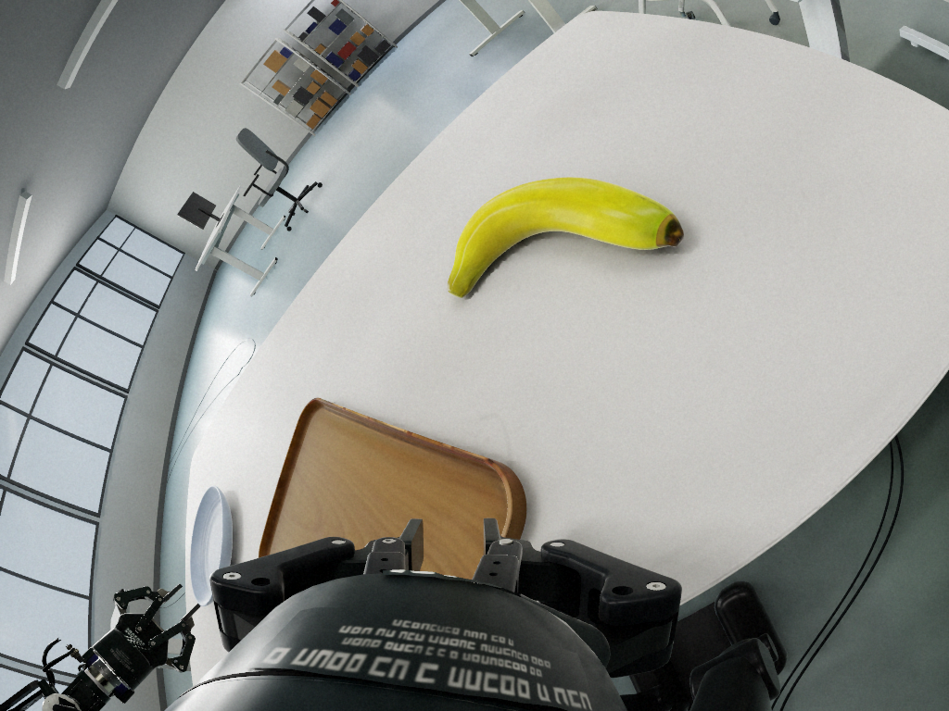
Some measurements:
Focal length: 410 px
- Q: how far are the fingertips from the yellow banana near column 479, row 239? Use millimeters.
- about 223 millimeters
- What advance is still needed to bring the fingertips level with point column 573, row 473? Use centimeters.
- about 3.1 centimeters
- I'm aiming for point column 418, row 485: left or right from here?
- left
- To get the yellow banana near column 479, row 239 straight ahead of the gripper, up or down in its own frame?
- up
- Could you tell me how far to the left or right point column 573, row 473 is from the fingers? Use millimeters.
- 65 millimeters to the right
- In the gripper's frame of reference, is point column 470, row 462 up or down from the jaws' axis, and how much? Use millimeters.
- 28 millimeters up
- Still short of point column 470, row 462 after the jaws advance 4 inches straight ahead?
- no
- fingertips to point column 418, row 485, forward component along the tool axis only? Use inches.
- about 3.9 inches
